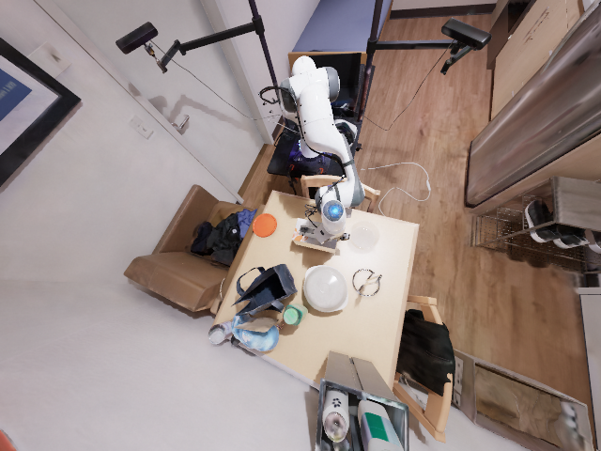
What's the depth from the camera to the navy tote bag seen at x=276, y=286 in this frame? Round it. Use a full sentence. The navy tote bag seen at x=276, y=286 sits about 38 inches away.
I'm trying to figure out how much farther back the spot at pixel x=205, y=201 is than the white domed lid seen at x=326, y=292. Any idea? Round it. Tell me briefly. About 30 inches further away.
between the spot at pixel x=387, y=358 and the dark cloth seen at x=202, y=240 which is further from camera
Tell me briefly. The dark cloth seen at x=202, y=240 is more distant.
